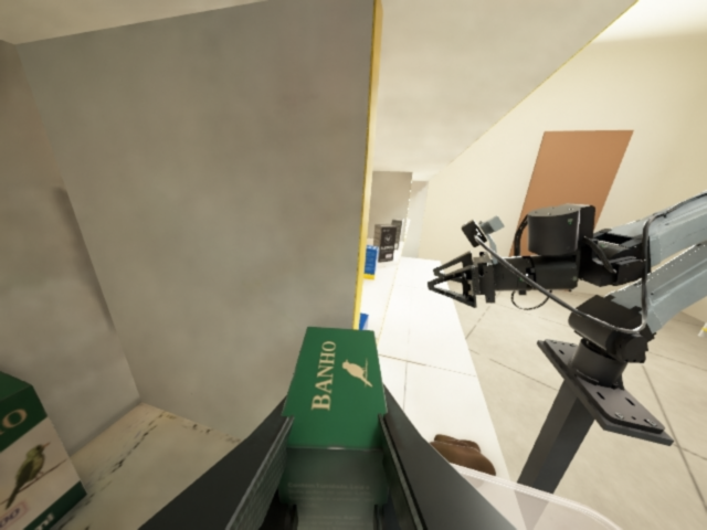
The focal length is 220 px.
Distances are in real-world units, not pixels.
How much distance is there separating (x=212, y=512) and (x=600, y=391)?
59.7 centimetres

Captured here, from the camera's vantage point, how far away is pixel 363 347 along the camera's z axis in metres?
0.093

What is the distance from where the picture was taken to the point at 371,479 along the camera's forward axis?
0.061 metres

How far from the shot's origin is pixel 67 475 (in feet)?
0.479

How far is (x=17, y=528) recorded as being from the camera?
128mm

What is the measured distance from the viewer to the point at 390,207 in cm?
95.2

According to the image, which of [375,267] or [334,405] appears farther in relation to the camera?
[375,267]

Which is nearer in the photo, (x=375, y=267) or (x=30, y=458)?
(x=30, y=458)

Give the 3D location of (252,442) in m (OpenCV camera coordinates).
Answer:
(-0.024, 0.042, 0.053)

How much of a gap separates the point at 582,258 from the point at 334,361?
1.419 feet

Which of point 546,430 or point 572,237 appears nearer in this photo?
point 572,237

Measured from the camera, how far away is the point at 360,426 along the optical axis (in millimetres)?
62

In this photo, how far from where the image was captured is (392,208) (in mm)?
951

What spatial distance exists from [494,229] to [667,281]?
28.7 centimetres

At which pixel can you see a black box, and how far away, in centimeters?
(387, 242), 67.4 centimeters

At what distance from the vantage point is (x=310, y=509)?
0.215 ft

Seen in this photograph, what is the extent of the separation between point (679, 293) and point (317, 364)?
0.572m

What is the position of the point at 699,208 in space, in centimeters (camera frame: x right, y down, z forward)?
(48.5, -8.0, 31.2)
